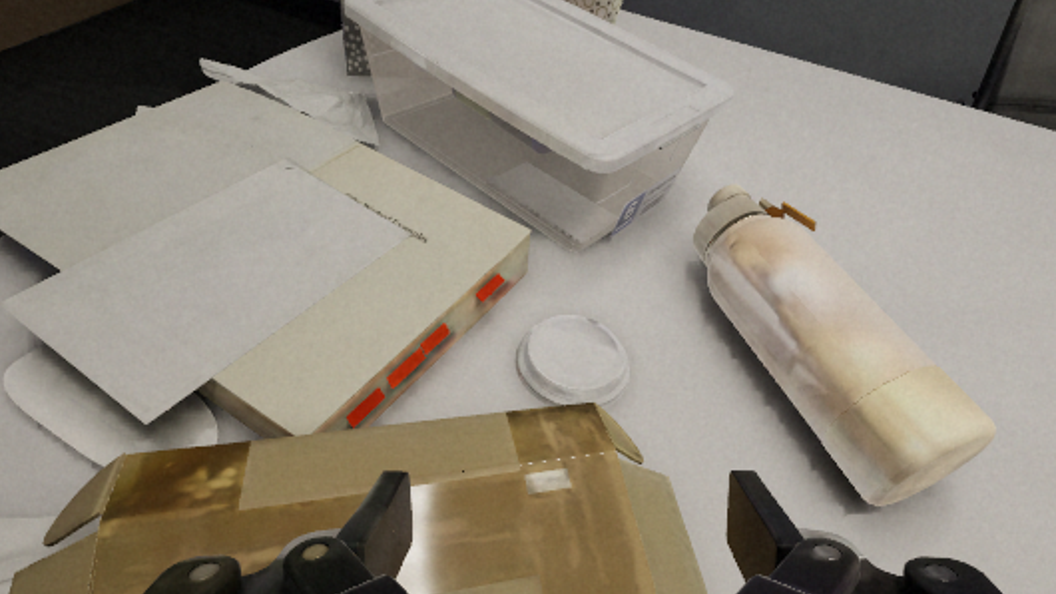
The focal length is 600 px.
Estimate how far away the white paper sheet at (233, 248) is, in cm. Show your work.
Real span ≈ 21.3 cm
Edges: (72, 364), (325, 183)
Apparent span = sqrt((325 - 72)^2 + (364 - 183)^2) = 311 px
Distance from the camera = focal length * real span / apparent span = 600 * 21.3 / 311 = 41.1 cm
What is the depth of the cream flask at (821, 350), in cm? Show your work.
Real span ≈ 23.2 cm
Edges: (711, 239), (945, 476)
Apparent span = sqrt((945 - 711)^2 + (476 - 239)^2) = 333 px
Distance from the camera = focal length * real span / apparent span = 600 * 23.2 / 333 = 41.8 cm
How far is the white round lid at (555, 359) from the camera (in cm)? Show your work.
Real span ≈ 8.8 cm
Edges: (514, 358), (629, 363)
Apparent span = sqrt((629 - 514)^2 + (363 - 358)^2) = 115 px
Distance from the camera = focal length * real span / apparent span = 600 * 8.8 / 115 = 45.9 cm
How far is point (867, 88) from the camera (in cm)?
90.5
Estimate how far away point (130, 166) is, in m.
0.476
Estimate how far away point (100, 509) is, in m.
0.274
